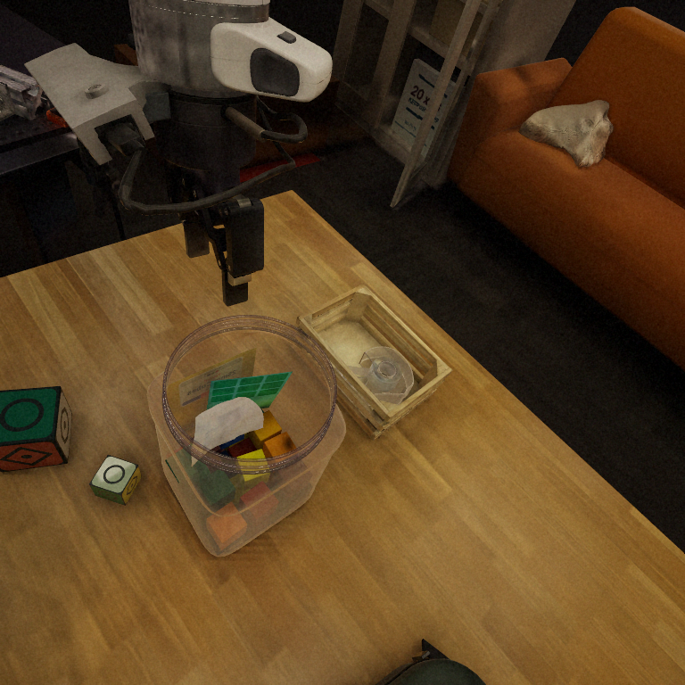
the cube seen at (118, 474) grip opening: 0.039 metres.
distance between the clear plastic jar seen at (295, 372) and the cube seen at (118, 474): 0.184 metres.
deeper of the clear plastic jar seen at (295, 372) and the wooden box seen at (342, 349): The wooden box.
